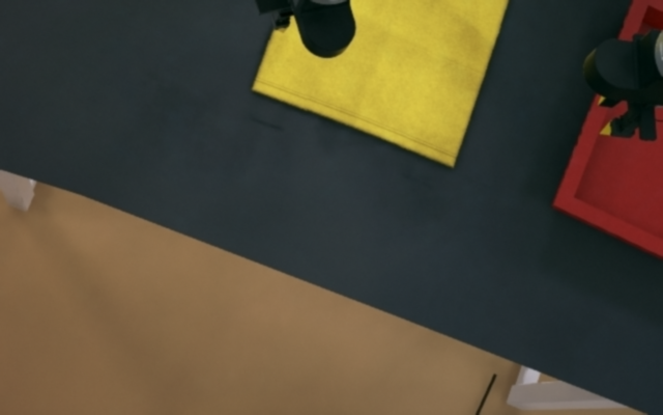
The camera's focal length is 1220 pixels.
Say which is nearer to the lens: the surface at (174, 264) or the surface at (543, 285).
Answer:
Going with the surface at (543, 285).
Need to know if the surface at (180, 298) is further from the camera than the surface at (641, 6).
Answer:
Yes
The surface at (34, 102) — depth?
Answer:
The depth is 1.60 m.
